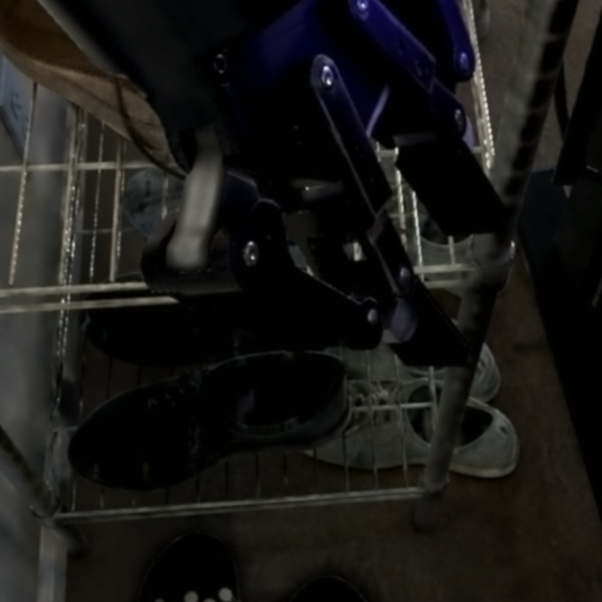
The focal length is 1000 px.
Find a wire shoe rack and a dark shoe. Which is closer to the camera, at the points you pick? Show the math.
Wire shoe rack: at (552, 12), depth: about 43.3 cm
Dark shoe: at (307, 391), depth: about 101.1 cm
Depths: 43.3 < 101.1
Answer: wire shoe rack
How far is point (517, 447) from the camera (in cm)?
115.4
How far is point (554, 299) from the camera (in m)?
1.22
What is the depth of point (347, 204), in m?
0.25
